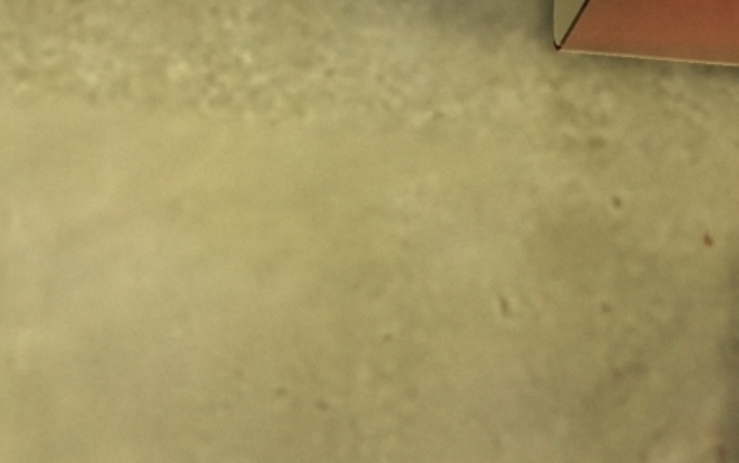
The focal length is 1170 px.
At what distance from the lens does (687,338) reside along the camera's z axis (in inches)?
8.92

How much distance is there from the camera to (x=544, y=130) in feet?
0.762

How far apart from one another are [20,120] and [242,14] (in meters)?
0.048

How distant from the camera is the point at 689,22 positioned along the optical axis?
181 mm

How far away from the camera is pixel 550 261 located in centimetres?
22.8

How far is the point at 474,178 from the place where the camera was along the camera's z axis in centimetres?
23.1

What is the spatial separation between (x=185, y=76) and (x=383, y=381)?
71 mm

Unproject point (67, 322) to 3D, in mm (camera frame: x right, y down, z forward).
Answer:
(-58, 18, 225)

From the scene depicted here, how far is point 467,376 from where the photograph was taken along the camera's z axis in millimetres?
225

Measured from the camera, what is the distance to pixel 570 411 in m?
0.224

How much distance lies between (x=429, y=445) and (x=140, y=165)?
0.078m

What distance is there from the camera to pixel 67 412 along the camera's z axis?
0.730 ft

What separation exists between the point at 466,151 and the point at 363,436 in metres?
0.059

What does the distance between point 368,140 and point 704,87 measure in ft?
0.220

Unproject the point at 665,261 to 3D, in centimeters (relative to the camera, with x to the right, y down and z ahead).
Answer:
(5.8, 0.6, 22.9)

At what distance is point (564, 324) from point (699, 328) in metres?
0.026

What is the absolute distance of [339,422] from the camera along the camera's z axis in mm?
223

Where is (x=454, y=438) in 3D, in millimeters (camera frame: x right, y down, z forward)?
(16, 40, 223)
